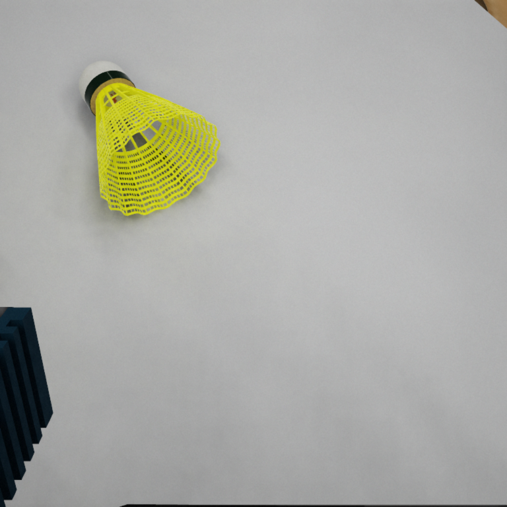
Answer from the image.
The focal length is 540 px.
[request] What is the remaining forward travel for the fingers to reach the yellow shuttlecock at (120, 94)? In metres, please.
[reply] That'd be 0.192 metres.
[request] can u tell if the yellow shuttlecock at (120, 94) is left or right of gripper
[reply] That's left.
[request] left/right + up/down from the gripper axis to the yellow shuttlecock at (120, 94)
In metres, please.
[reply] Move 0.070 metres to the left and 0.016 metres up.
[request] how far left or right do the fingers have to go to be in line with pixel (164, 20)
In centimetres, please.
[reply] My estimate is 5.9 centimetres to the left.
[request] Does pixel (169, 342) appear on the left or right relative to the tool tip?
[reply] Going by the photo, left.
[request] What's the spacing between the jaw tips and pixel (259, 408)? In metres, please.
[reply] The gap is 0.176 metres.
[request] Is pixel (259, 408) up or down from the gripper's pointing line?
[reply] In the gripper's frame, pointing straight at pixel (259, 408) requires the gripper to move down.
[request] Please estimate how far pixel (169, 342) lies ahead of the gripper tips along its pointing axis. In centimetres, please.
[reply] Estimated 14.1 centimetres.
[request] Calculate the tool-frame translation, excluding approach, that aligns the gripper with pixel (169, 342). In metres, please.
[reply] To center pixel (169, 342) on the tool axis, the gripper moves 0.047 metres to the left and 0.095 metres down.
